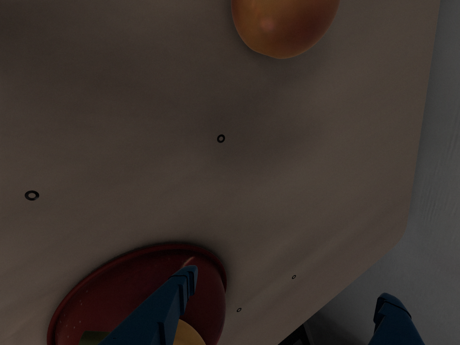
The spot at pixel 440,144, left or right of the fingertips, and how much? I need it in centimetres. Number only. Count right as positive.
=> +30.6
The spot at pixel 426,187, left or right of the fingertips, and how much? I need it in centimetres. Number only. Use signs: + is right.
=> +33.2
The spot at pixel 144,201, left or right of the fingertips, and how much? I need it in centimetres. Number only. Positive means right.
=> -6.8
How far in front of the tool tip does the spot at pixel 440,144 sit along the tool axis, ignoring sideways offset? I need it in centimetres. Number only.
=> 25.8
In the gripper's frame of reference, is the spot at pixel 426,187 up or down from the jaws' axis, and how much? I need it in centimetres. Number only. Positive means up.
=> -6.9
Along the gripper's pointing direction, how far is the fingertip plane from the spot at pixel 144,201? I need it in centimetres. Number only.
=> 8.0
